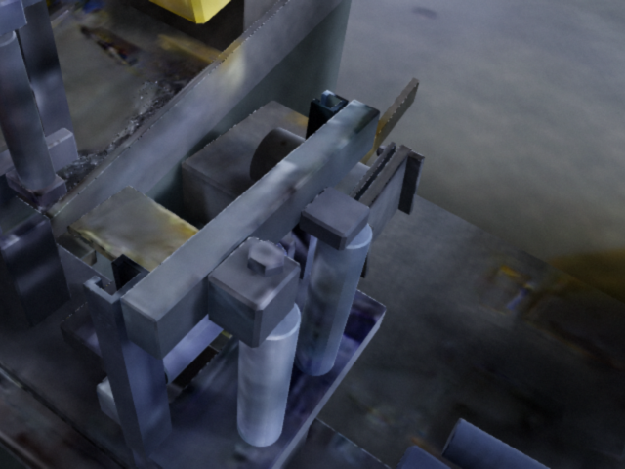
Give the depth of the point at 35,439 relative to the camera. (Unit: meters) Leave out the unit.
0.638
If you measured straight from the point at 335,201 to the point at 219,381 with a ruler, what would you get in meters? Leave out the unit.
0.196
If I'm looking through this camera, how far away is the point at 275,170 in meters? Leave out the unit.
0.373
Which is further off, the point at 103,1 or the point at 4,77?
point at 103,1
